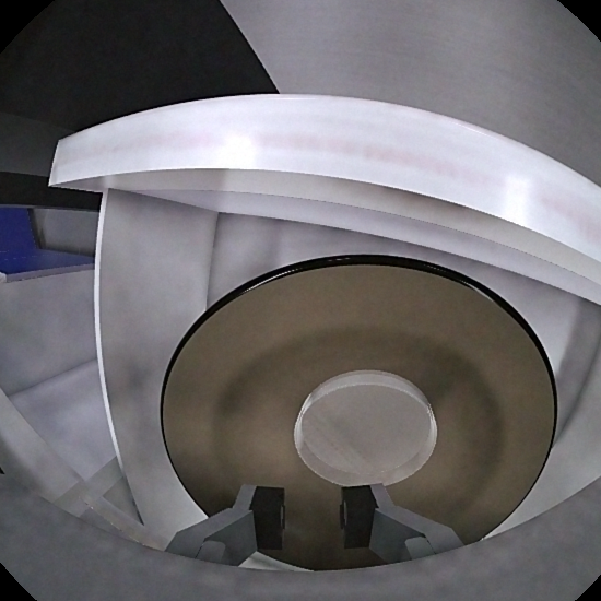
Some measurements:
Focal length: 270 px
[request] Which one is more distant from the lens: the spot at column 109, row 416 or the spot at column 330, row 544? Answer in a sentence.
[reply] The spot at column 330, row 544 is the more distant one.
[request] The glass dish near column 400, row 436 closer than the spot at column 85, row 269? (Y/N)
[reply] Y
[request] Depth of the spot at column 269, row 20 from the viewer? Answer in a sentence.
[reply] Its depth is about 63.4cm.
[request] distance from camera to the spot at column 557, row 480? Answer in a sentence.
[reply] I'd estimate 13.3cm.
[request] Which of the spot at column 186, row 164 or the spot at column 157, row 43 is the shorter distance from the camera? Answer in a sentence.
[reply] The spot at column 186, row 164 is closer.
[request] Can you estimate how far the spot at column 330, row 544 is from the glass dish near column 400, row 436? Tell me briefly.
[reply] ~10.8cm
